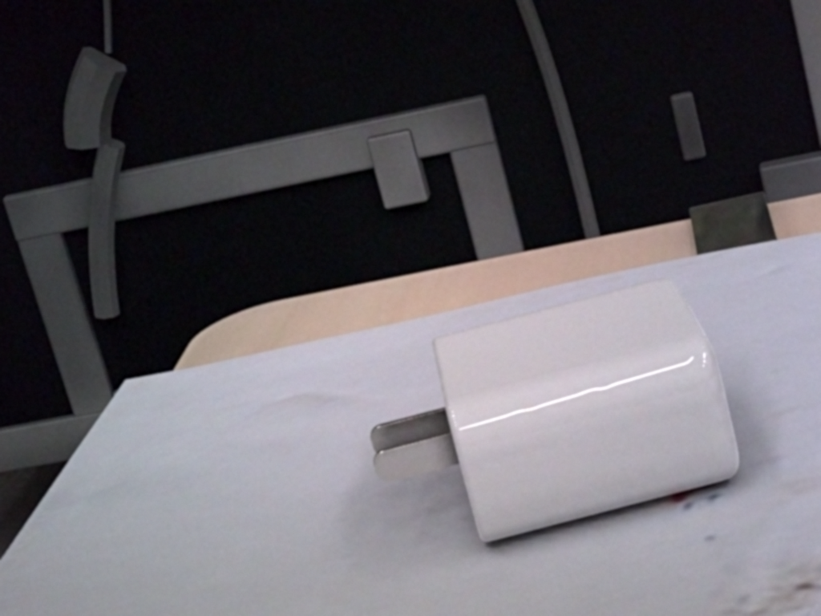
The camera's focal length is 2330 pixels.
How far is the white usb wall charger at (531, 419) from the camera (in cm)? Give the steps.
Real size ≈ 6.6 cm
Edge pixels: (373, 461), (719, 371)
Size in the image = √((719 - 373)² + (461 - 371)²) = 358 px
Depth = focal length × real size / size in the image = 2330 × 6.6 / 358 = 43.0 cm
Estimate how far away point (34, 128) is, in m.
1.948
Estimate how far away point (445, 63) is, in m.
1.876
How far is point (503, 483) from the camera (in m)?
0.411
